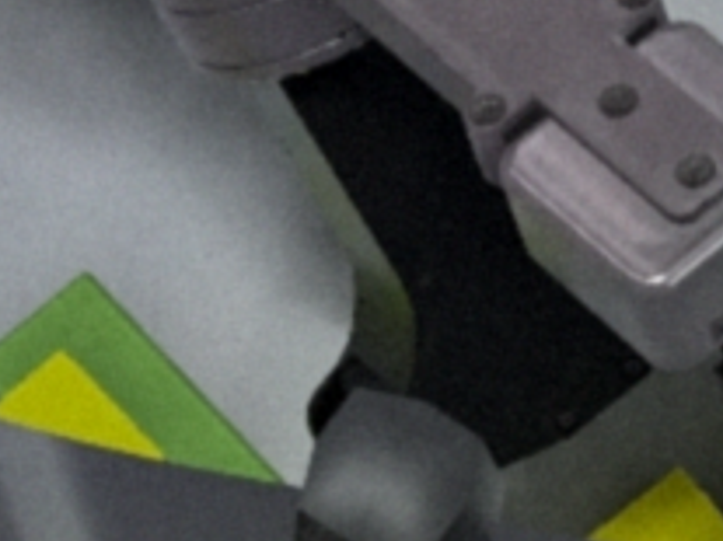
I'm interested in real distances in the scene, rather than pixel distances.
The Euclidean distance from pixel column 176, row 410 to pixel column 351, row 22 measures 14 cm.
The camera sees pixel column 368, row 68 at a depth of 99 cm.
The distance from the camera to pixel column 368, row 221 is 100 cm.
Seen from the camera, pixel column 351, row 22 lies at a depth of 97 cm.
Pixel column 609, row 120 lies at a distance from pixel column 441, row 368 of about 14 cm.
